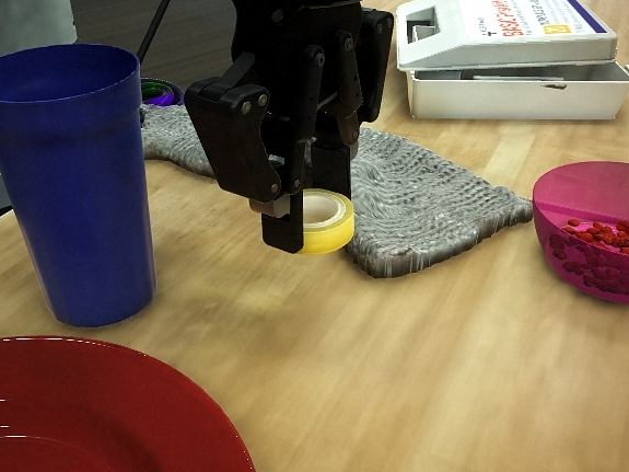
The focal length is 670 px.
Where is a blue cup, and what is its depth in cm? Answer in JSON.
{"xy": [59, 119], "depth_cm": 32.1}
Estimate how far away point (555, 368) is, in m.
0.368
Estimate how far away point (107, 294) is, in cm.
38.8
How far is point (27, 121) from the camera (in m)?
0.319
